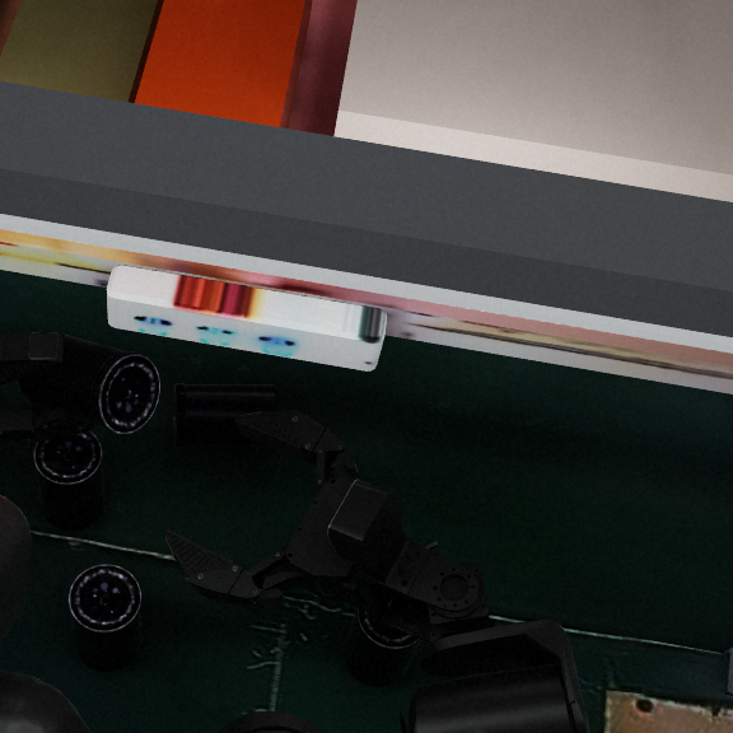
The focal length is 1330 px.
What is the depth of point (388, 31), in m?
0.722
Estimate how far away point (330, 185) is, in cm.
46.1
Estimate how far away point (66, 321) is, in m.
1.400
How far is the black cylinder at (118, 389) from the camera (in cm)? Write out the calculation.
True span ≈ 8.5 cm
Endpoints: (53, 366), (157, 404)
Apparent span = √((157 - 53)² + (404 - 366)²) = 111 px
Depth = focal length × true span / apparent span = 1330 × 8.5 / 111 = 101.8 cm
